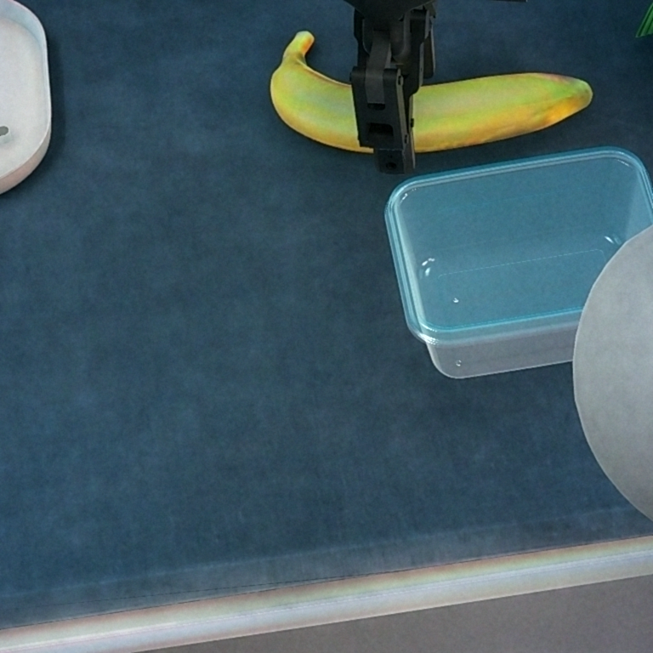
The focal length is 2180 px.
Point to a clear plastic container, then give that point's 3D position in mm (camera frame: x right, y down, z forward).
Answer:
[532,354], at (107, 14, 1129)

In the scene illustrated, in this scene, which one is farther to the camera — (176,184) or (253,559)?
(176,184)

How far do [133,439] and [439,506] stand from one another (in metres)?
0.167

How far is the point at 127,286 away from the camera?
3.957ft

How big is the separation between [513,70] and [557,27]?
44 mm

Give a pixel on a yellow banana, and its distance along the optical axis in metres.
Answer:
(532, 94), 1.226 metres

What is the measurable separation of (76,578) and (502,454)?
225mm

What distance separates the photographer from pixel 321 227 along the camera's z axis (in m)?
1.221

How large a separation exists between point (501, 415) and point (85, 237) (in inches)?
10.48

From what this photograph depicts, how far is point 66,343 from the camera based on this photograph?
1.185 meters

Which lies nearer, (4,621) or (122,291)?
(4,621)

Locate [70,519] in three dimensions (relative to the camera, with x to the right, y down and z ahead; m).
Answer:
(-0.131, 0.099, 1.114)

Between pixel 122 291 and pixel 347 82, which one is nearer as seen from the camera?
pixel 122 291

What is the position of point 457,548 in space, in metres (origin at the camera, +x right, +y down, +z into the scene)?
(0.067, 0.113, 1.103)

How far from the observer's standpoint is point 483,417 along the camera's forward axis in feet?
3.713

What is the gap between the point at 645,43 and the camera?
4.224 ft

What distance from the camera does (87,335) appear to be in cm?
118.7

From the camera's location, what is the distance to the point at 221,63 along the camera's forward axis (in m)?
1.307

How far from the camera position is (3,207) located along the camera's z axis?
1250 millimetres
